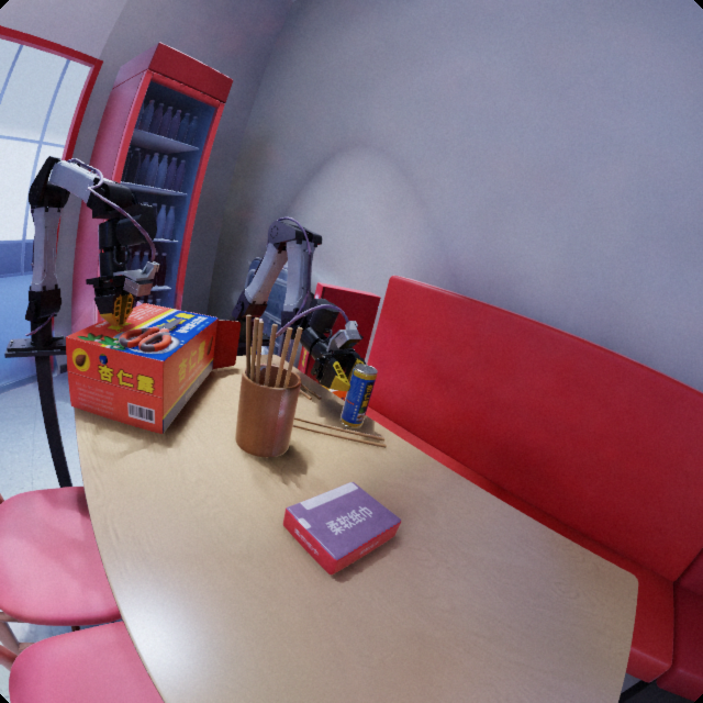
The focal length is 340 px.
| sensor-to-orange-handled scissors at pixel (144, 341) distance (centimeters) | 49.4 |
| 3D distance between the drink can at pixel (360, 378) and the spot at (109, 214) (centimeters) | 59.1 |
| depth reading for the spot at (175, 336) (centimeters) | 58.5 |
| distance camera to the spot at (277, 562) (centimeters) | 34.4 |
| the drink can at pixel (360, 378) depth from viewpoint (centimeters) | 67.8 |
